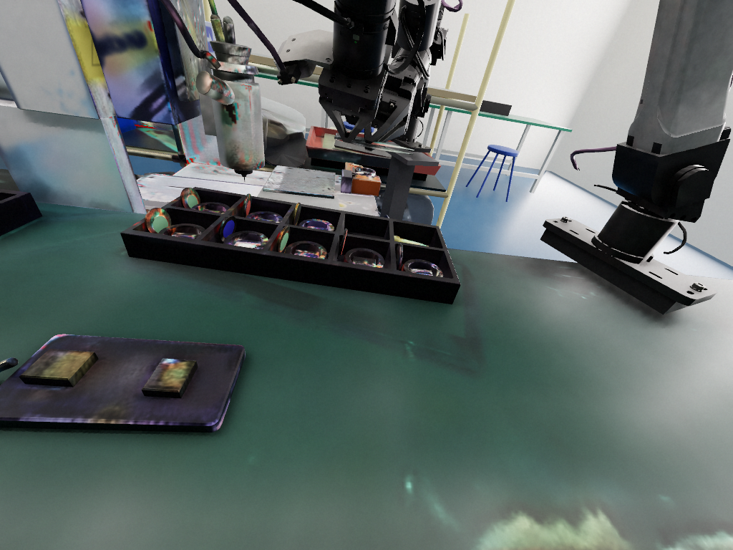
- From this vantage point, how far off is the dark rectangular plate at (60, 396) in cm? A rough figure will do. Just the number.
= 18
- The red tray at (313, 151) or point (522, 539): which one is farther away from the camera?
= red tray at (313, 151)
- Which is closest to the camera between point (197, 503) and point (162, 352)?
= point (197, 503)
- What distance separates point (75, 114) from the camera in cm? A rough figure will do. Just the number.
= 31
